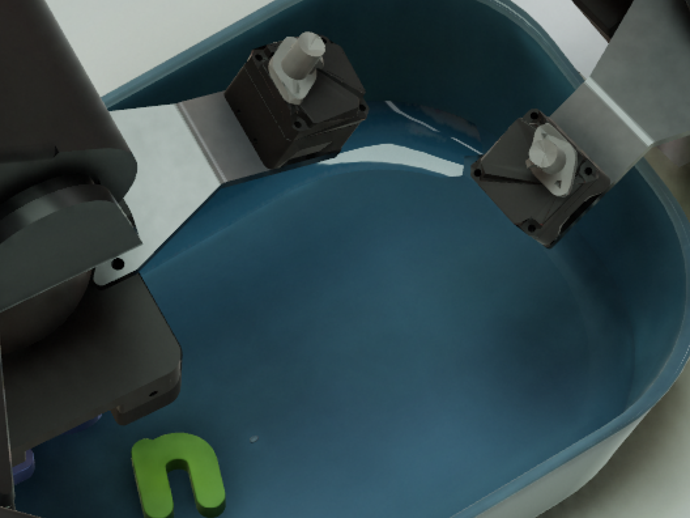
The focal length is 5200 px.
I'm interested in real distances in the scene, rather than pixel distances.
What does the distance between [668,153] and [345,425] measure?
0.418 feet

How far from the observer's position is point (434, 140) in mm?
1487

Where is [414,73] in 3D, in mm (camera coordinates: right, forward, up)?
(20, 1477, 53)

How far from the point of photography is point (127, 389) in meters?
1.302

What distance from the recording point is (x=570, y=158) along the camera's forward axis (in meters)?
1.350

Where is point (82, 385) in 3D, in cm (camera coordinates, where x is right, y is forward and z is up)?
(-6.6, 130.2, -3.2)

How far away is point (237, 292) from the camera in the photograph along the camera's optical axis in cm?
146.7

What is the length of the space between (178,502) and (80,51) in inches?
5.88

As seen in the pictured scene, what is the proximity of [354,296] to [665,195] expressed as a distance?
0.102 metres

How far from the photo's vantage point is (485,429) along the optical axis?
1.447m

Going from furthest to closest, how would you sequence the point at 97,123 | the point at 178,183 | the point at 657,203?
the point at 657,203, the point at 178,183, the point at 97,123

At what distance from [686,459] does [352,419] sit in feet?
0.308

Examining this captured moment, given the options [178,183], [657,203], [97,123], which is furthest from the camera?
[657,203]

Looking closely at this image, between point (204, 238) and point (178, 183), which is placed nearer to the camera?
point (178, 183)

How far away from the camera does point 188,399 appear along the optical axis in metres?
1.451

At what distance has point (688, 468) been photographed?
1.445 metres

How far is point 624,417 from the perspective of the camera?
1.385m

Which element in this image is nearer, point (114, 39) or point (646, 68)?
point (646, 68)

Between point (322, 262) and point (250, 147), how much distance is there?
144 mm

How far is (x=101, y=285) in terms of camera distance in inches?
51.54

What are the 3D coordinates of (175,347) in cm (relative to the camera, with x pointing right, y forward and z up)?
(-4.3, 130.7, -2.2)

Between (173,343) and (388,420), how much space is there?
0.502 ft

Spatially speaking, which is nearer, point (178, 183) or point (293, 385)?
point (178, 183)
